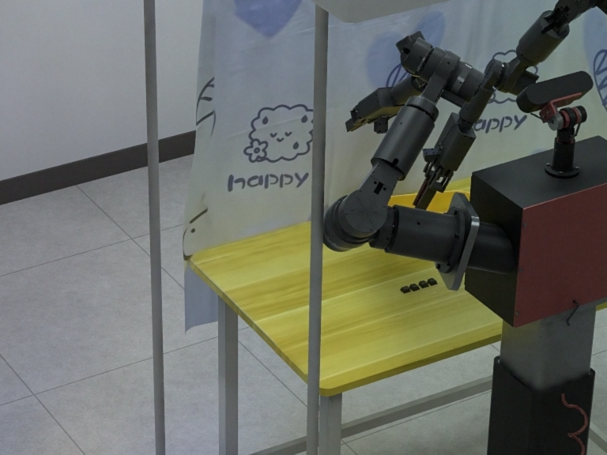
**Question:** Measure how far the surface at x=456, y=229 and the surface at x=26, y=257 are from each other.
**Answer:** About 8.0 ft.

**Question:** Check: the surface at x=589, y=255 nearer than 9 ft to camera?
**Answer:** No.

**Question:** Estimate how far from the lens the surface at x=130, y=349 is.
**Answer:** About 17.9 ft.

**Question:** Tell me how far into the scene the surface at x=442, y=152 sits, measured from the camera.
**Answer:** About 14.5 ft.

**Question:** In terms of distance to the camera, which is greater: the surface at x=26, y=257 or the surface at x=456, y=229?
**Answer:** The surface at x=26, y=257.

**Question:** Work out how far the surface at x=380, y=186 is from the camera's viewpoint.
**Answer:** About 12.1 ft.

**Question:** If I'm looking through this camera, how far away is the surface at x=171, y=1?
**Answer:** About 20.2 ft.

